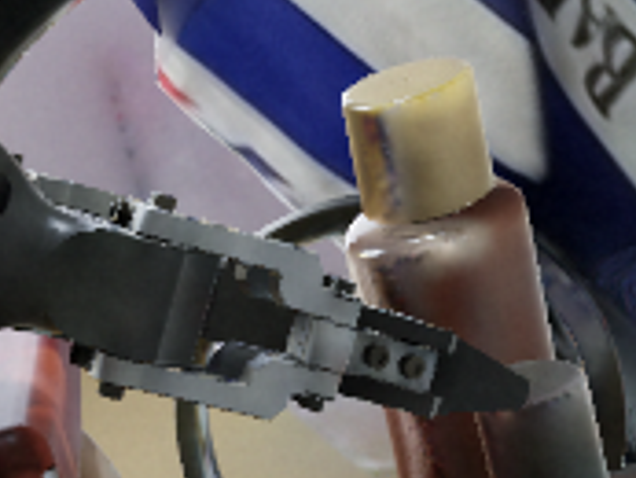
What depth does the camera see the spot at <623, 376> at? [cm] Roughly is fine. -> 69
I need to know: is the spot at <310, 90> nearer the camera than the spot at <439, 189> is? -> no
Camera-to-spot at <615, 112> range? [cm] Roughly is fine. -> 65
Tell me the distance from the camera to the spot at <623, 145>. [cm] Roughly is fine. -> 65
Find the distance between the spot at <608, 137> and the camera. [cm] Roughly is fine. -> 65
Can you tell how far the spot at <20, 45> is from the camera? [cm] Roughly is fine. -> 65
